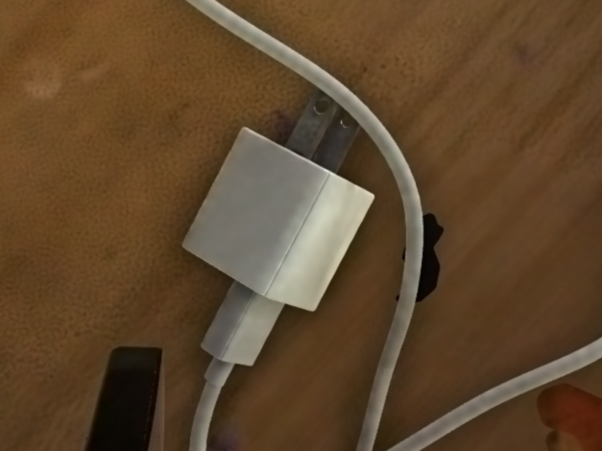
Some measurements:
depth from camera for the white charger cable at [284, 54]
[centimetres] 23.4 cm
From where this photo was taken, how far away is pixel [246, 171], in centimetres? 24.4 cm
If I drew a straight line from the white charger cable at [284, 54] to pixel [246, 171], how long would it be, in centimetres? 2.6 cm
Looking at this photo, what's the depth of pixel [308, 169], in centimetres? 23.7 cm
